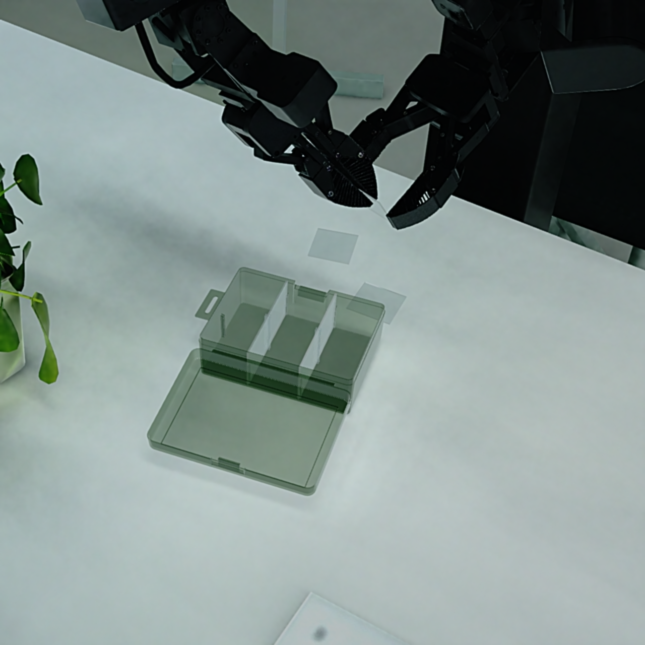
3D distance between the green potted plant at pixel [14, 361] and point [462, 619] (m): 0.491
nearer item, the short clear divider at pixel [321, 247] vs the green potted plant at pixel [14, 361]: green potted plant
point [615, 246] depth beyond the long clear divider at pixel [266, 332] (m): 1.335
depth at point [462, 619] (m): 0.962
point [334, 452] depth (m): 1.083
distance the long clear divider at pixel [266, 332] to point [405, 330] (m): 0.153
depth reading for point [634, 132] (m): 1.992
nearer item, point [116, 544] vs point [405, 330]: point [116, 544]
